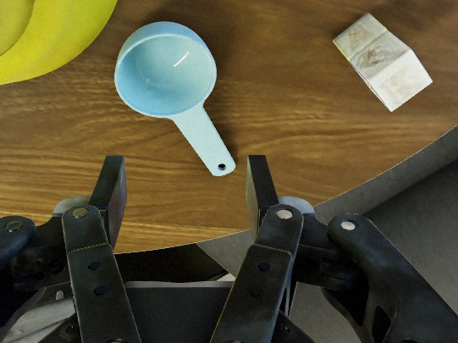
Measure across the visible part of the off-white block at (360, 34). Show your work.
True size ~ 2.9 cm
Endpoints: (340, 50), (377, 21)
Apparent size = sqrt((377 - 340)**2 + (50 - 21)**2) = 47 px
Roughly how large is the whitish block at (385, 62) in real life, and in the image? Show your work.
True size ~ 4.0 cm
Endpoints: (370, 43), (412, 96)
Apparent size = sqrt((412 - 370)**2 + (96 - 43)**2) = 68 px
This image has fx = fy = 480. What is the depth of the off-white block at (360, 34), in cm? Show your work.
Depth = focal length * true size / apparent size = 480 * 2.9 / 47 = 29.6 cm
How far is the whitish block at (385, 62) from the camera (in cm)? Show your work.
Depth = focal length * true size / apparent size = 480 * 4.0 / 68 = 28.2 cm
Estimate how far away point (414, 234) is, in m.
1.241
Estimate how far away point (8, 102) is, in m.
0.321
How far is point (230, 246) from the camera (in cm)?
137.5
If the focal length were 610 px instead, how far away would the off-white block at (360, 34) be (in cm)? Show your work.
Depth = focal length * true size / apparent size = 610 * 2.9 / 47 = 37.6 cm
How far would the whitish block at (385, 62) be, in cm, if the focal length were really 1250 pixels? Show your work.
Depth = focal length * true size / apparent size = 1250 * 4.0 / 68 = 73.5 cm
